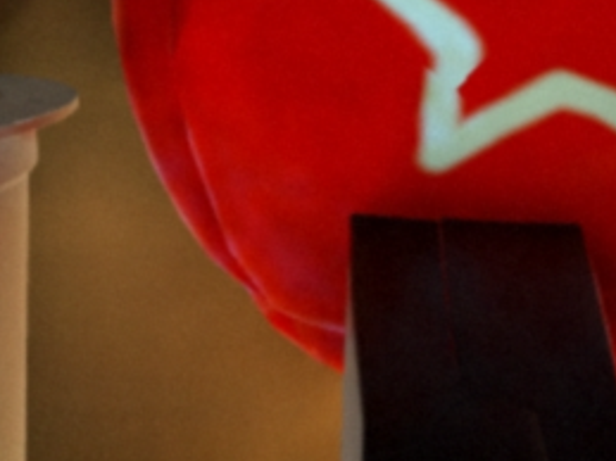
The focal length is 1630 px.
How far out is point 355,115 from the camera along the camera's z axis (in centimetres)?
8.3

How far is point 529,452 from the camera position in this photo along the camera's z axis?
0.063m

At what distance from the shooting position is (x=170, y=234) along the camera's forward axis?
0.138m

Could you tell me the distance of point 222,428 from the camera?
146 mm

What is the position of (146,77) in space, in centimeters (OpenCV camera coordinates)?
(-0.9, -0.8, 9.0)

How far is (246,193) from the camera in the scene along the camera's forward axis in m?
0.088

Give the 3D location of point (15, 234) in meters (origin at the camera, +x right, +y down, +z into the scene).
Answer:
(-0.019, 0.000, 0.108)

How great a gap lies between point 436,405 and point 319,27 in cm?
2.4

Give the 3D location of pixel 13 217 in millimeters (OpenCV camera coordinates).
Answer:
(-19, -1, 107)

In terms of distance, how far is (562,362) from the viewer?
7.0cm

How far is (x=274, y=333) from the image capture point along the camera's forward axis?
14.2 cm

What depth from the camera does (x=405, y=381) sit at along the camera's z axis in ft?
0.223

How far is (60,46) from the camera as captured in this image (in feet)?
0.430
